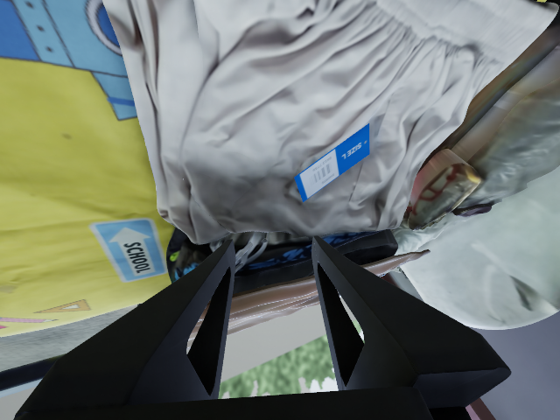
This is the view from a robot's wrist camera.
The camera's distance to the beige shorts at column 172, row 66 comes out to 120 millimetres.
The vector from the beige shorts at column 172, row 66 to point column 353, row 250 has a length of 289 millimetres.
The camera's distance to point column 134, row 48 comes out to 121 millimetres.
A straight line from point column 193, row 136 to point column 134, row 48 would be 61 millimetres long.
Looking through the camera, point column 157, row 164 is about 184 millimetres away.
